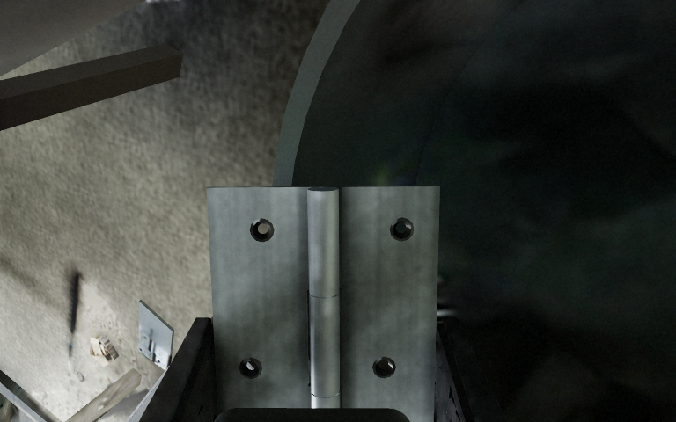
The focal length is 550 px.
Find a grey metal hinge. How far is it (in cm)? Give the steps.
Location: (245, 283)
Endpoints: (212, 303), (436, 303)
Size in the image = 436 - 212 = 224 px
True size ~ 5.6 cm
Distance from the camera = focal length * true size / size in the image = 550 * 5.6 / 224 = 13.8 cm
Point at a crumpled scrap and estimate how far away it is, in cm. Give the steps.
Location: (103, 350)
Endpoints: (90, 338), (113, 360)
Size in the image = sqrt((113 - 90)**2 + (360 - 338)**2) = 32 px
True size ~ 6.0 cm
Distance from the camera = focal length * true size / size in the image = 550 * 6.0 / 32 = 103.1 cm
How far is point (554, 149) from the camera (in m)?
0.20
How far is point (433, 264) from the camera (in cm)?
13.5
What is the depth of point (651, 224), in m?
0.20
